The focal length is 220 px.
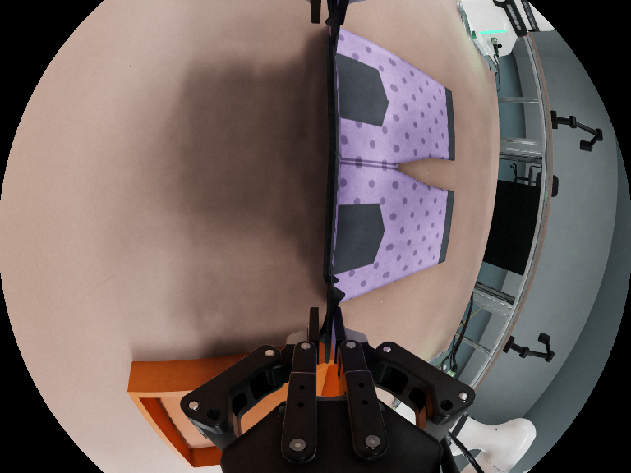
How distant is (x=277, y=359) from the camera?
9.6 cm

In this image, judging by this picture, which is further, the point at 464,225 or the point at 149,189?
the point at 464,225

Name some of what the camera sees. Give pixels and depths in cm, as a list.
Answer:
- black rectangular panel [513, 233]: 118.7 cm
- shorts [381, 211]: 22.6 cm

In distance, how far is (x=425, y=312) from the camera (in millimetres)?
363

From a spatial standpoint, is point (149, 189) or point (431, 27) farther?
point (431, 27)

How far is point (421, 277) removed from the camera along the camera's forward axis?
0.32m

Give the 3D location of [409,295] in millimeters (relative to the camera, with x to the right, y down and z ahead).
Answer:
(147, 92, 311)

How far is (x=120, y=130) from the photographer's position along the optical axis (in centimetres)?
9.6

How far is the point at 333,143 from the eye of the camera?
11.3cm

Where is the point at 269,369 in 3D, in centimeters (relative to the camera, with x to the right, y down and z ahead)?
(-2.3, 6.8, 9.5)

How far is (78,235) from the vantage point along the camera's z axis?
9.4cm

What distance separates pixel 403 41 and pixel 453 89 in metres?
0.14

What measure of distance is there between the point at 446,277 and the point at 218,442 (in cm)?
43.2

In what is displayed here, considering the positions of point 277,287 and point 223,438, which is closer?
point 223,438

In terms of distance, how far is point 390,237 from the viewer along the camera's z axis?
245 mm

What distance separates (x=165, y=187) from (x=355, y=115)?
0.17 meters

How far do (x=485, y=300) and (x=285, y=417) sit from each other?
1153mm

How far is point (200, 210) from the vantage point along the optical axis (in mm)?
143
